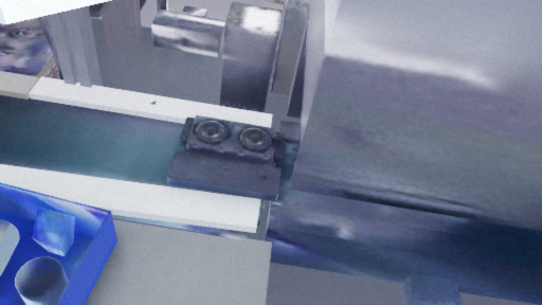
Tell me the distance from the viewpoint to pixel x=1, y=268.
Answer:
47.3 centimetres
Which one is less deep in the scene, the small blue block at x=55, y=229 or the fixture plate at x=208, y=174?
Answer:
the small blue block
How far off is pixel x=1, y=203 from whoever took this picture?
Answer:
54.1 centimetres
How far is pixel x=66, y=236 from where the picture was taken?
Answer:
50.1 centimetres
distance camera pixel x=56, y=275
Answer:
46.9 centimetres
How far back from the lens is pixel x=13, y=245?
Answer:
49.9 centimetres
